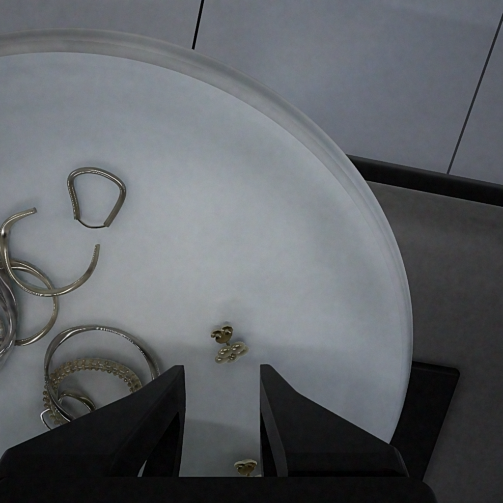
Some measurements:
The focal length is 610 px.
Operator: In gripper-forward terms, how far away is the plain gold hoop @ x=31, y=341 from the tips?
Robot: 0.028 m
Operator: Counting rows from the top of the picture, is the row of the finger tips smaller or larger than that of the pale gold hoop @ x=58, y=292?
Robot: larger
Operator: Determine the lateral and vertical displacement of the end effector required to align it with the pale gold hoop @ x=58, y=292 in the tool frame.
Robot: left by 0.054 m, then up by 0.016 m
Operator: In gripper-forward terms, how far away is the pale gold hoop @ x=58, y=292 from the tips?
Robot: 0.027 m
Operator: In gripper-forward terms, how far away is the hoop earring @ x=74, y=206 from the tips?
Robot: 0.029 m
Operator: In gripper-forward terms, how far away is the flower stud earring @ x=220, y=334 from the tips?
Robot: 0.025 m
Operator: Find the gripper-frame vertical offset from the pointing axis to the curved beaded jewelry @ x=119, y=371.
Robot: down by 0.013 m
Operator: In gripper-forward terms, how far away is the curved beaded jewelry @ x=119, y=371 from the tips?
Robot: 0.027 m
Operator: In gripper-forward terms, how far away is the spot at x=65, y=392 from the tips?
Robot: 0.027 m
